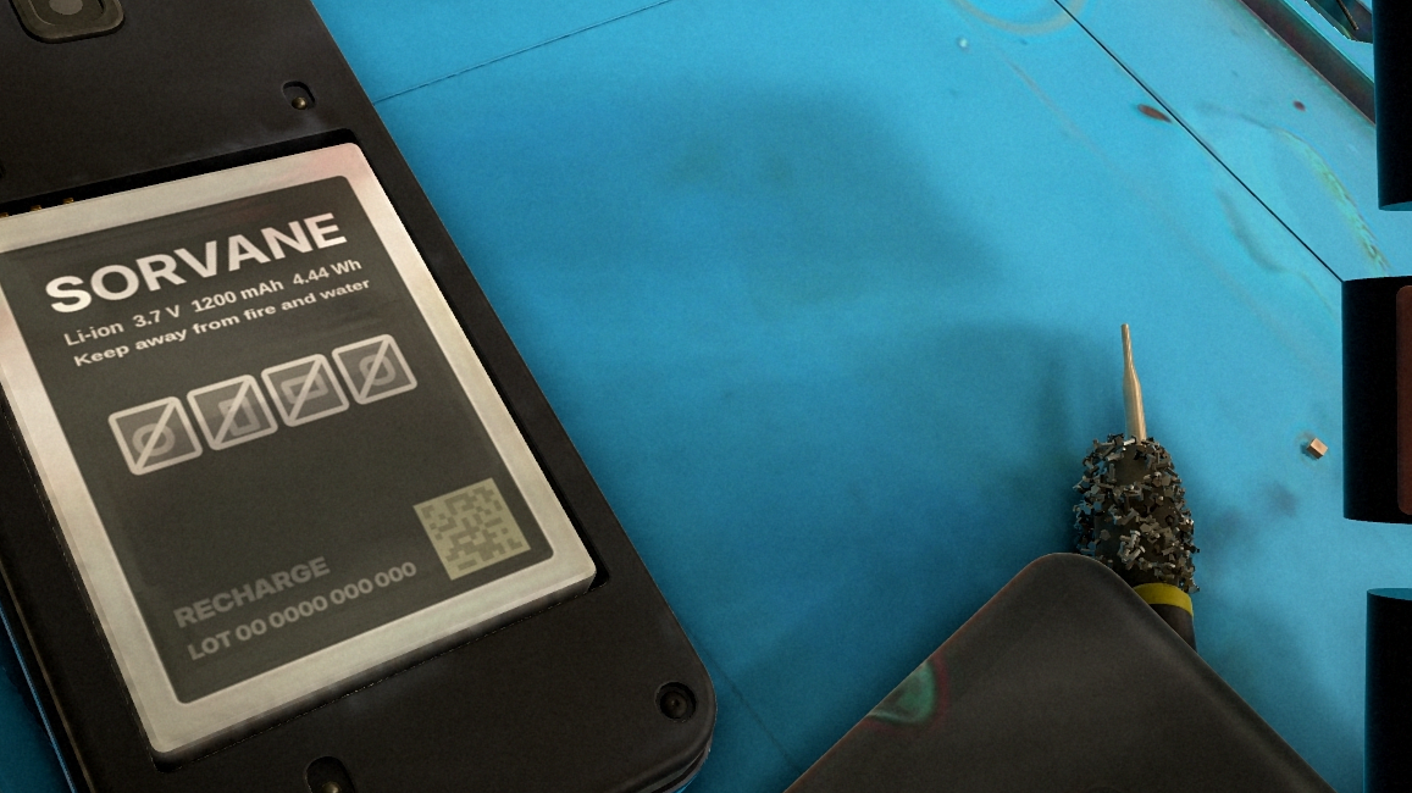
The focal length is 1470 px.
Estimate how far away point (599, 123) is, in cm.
18.4
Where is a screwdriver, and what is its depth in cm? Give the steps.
Location: (1161, 541)
Opposite edges: (1072, 511), (1182, 482)
Size in the image = √((1182 - 1072)² + (511 - 482)²) = 114 px
Actual size ≈ 1.3 cm
Distance from the camera = focal length · actual size / size in the image = 1470 · 1.3 / 114 = 16.8 cm
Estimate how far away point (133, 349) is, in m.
0.134
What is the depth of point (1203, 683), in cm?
14.6
